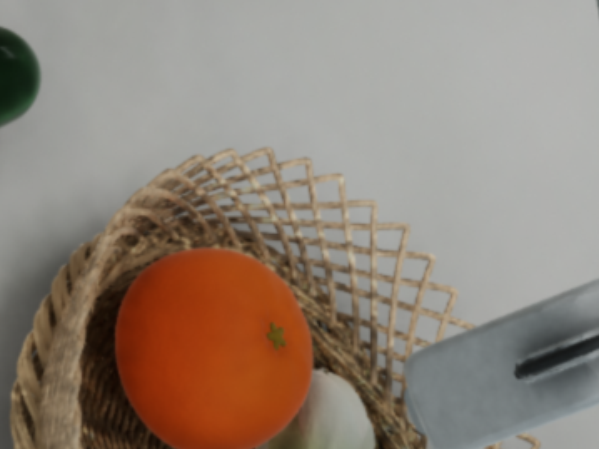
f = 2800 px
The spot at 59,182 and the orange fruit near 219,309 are 11cm apart.
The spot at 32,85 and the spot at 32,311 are 8cm apart.
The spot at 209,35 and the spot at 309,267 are 11cm apart.
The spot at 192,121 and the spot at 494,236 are 17cm apart.
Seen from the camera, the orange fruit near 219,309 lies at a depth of 100cm.
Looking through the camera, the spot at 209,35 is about 115cm away.
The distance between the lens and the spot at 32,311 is 104cm.
